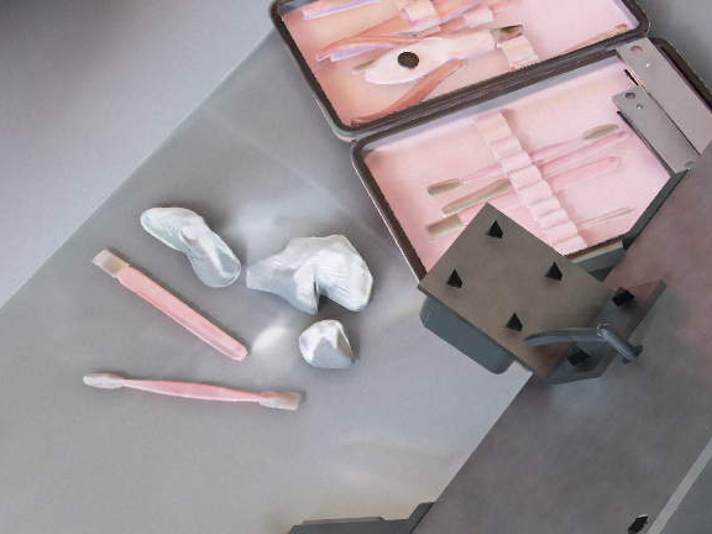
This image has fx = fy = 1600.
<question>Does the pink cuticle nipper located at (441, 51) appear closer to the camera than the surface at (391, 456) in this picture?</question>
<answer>no</answer>
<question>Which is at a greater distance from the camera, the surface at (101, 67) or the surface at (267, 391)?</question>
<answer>surface at (101, 67)</answer>
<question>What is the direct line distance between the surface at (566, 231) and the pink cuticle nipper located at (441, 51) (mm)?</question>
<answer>118</answer>
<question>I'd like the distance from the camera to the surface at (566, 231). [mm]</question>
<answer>645</answer>
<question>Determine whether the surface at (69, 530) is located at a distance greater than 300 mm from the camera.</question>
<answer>yes</answer>
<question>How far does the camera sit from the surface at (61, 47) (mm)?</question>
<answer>1446</answer>
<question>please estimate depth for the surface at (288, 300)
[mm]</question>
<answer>644</answer>
